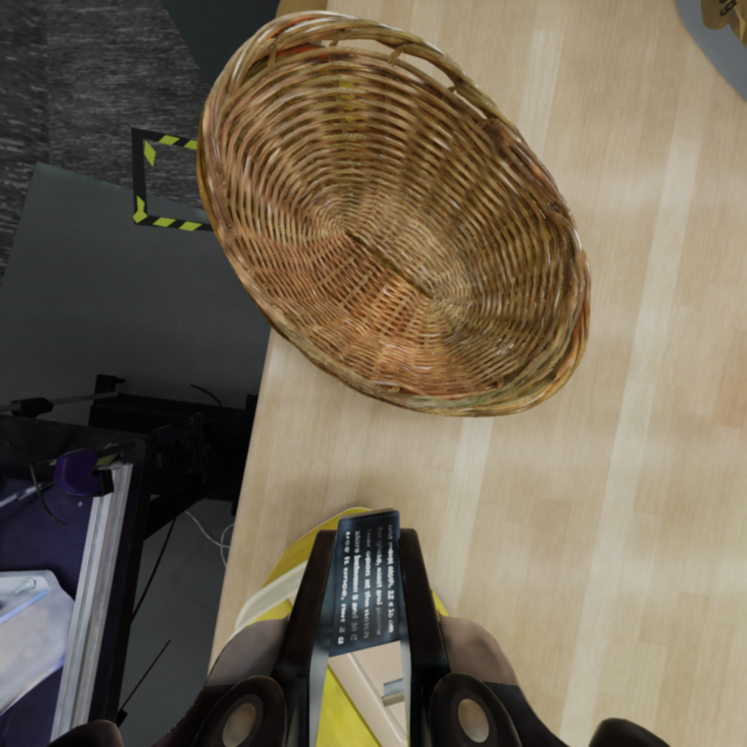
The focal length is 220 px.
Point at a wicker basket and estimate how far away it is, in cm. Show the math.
Position in the image: (280, 34)
Edges: (236, 50), (536, 380)
Size in the image = sqrt((536 - 236)**2 + (380 - 50)**2) = 446 px
True size ~ 23.0 cm
Depth = focal length * true size / size in the image = 220 * 23.0 / 446 = 11.3 cm
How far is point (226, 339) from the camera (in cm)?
116.6
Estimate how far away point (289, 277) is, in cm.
14.6
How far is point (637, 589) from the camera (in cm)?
18.9
